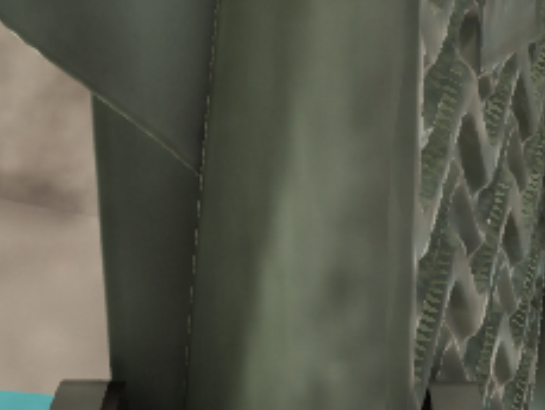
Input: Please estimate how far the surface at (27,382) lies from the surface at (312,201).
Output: 123 mm.
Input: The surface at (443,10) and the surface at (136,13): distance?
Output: 27 mm.
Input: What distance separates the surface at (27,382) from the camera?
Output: 214 mm.
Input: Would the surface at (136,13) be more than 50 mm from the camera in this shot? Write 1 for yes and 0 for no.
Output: 1
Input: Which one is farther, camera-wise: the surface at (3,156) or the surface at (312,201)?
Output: The surface at (3,156).
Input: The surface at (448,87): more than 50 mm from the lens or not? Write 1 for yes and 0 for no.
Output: 1
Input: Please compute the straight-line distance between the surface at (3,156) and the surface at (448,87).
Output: 176 mm.
